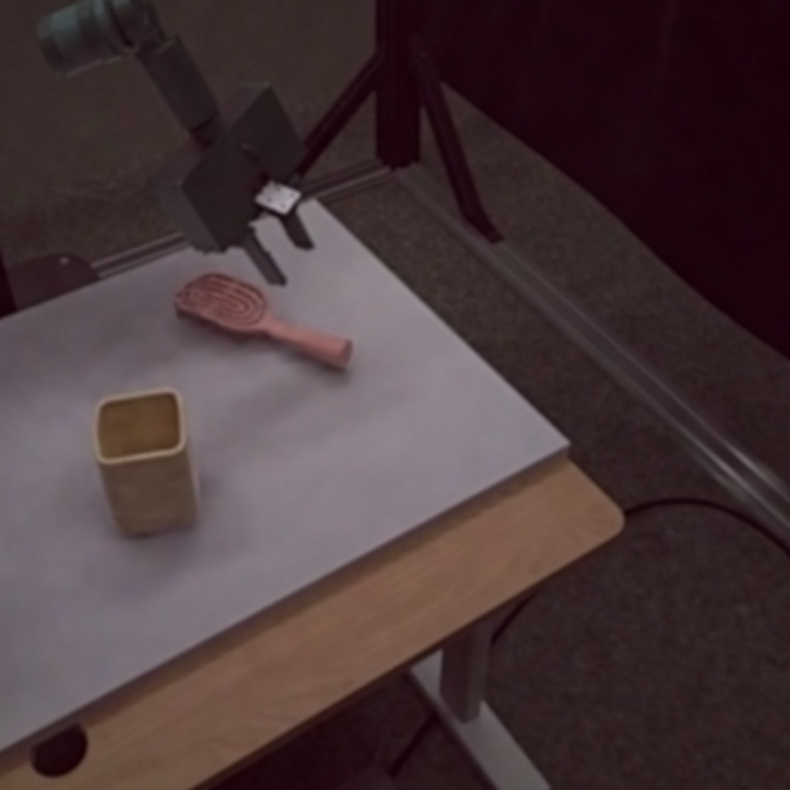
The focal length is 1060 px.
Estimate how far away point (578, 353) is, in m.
2.05
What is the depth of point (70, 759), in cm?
148.4
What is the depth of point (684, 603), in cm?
163.1
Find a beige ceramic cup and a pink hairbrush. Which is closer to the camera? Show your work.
Beige ceramic cup: at (131, 448), depth ≈ 103.2 cm
Pink hairbrush: at (219, 300), depth ≈ 120.8 cm
Depths: 103.2 < 120.8
Answer: beige ceramic cup
